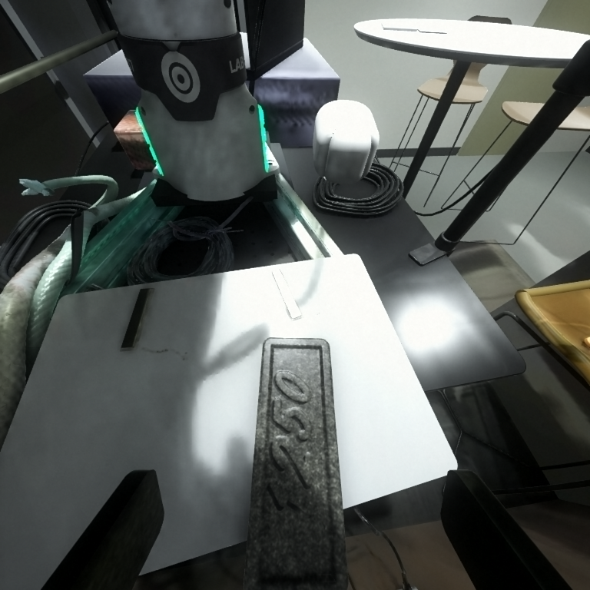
For the yellow chair @ (569, 324) versus the high chair @ (520, 119), the deeper object is the high chair.
Going straight from the dark cable coil @ (154, 250) to the white case @ (349, 155) covers 33 cm.
The distance of the yellow chair @ (569, 324) from the black cable coil @ (395, 183) is about 53 cm.
Measured in 3D, the distance from the grey block @ (286, 508) to the high chair @ (520, 119) is 201 cm.
